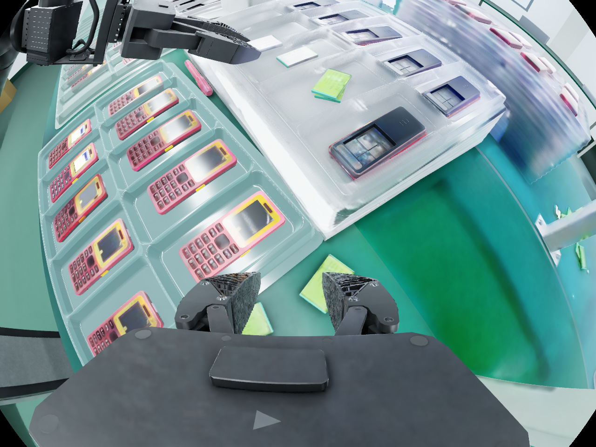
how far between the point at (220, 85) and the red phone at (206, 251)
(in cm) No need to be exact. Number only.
28
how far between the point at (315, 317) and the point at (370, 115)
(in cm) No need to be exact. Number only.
25
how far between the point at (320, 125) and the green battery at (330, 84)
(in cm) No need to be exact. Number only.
7
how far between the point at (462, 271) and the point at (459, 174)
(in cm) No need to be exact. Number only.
16
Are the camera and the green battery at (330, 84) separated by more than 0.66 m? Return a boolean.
false
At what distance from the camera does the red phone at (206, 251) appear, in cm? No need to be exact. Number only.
25
